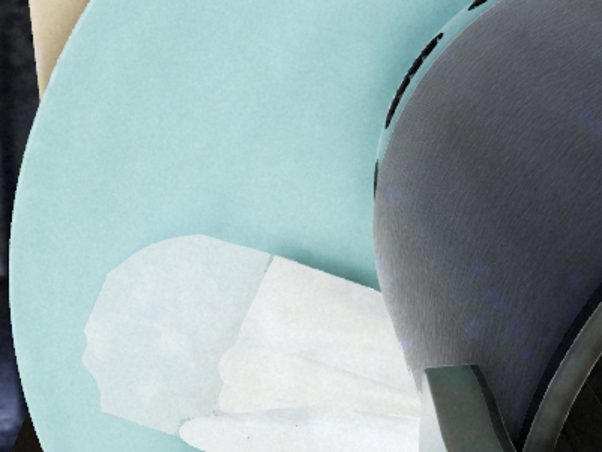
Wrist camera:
Question: Let me know the depth of the point at (x=574, y=171). Roughly is fine.
Answer: 0.16 m.

Question: Compute the depth of the point at (x=496, y=221) in camera coordinates. Roughly is fine.
Answer: 0.17 m.

Question: Depth to the point at (x=454, y=439), please. Roughly is fine.
Answer: 0.14 m.

Question: Could you estimate how much farther the point at (x=6, y=116) is from the camera than the point at (x=179, y=32)? Roughly is fine.
Answer: 0.78 m.

Question: Checking: how far is the point at (x=599, y=343) from my camera right now? Roughly is fine.
Answer: 0.13 m.

